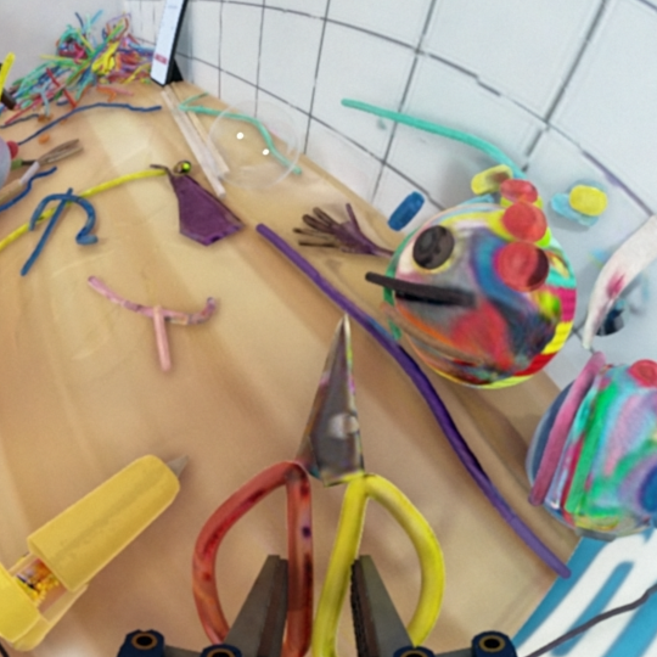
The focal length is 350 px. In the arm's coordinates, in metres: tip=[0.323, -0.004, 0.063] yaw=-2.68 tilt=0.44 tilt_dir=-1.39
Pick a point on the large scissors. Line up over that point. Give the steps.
Large scissors: at (338, 426)
Spot straight below the gripper: (306, 566)
Gap right in the picture ≈ 0.008 m
Gap up in the picture ≈ 0.063 m
Picture right, in the arm's axes = (cos(yaw), sin(yaw)) = (cos(-2.68), sin(-2.68)) = (-0.895, -0.445)
Picture up, in the arm's axes = (-sin(yaw), cos(yaw)) = (0.445, -0.895)
Move = gap right × picture right + gap up × picture up = 0.008 × (-0.895, -0.445) + 0.063 × (0.445, -0.895) = (0.021, -0.060) m
Target = tip + move = (0.323, -0.004) + (0.021, -0.060) = (0.344, -0.064) m
Length of the move = √(0.021² + (-0.060)²) = 0.064 m
Lined up before the move (within 0.02 m)? 0.064 ≥ 0.02, so no
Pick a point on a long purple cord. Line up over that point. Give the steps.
Long purple cord: at (414, 371)
Spot straight below the gripper: (306, 566)
Gap right in the picture ≈ 0.063 m
Gap up in the picture ≈ 0.111 m
Picture right, in the arm's axes = (cos(yaw), sin(yaw)) = (cos(-2.68), sin(-2.68)) = (-0.895, -0.445)
Picture up, in the arm's axes = (-sin(yaw), cos(yaw)) = (0.445, -0.895)
Move = gap right × picture right + gap up × picture up = 0.063 × (-0.895, -0.445) + 0.111 × (0.445, -0.895) = (-0.007, -0.127) m
Target = tip + move = (0.323, -0.004) + (-0.007, -0.127) = (0.316, -0.131) m
Length of the move = √((-0.007)² + (-0.127)²) = 0.127 m
Lined up before the move (within 0.02 m)? 0.127 ≥ 0.02, so no
